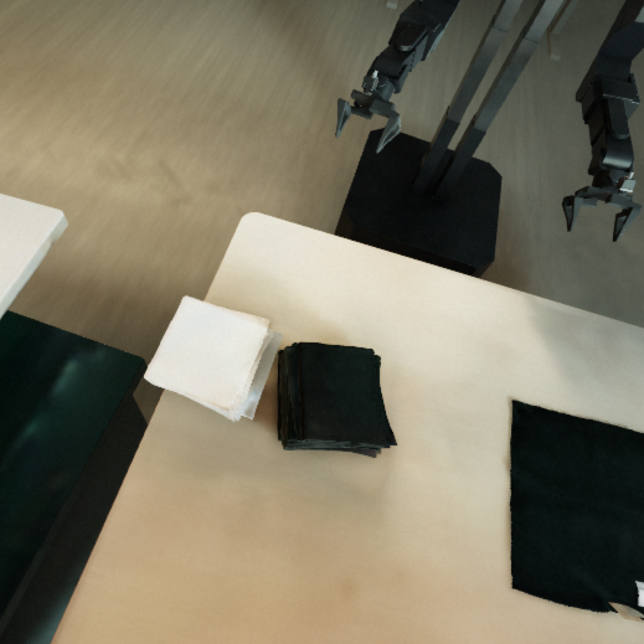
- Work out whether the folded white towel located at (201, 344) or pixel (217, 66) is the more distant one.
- Pixel (217, 66), I'd say.
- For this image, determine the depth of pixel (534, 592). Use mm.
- About 735 millimetres from the camera.
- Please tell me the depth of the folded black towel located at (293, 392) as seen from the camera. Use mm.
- I'd say 708 millimetres.
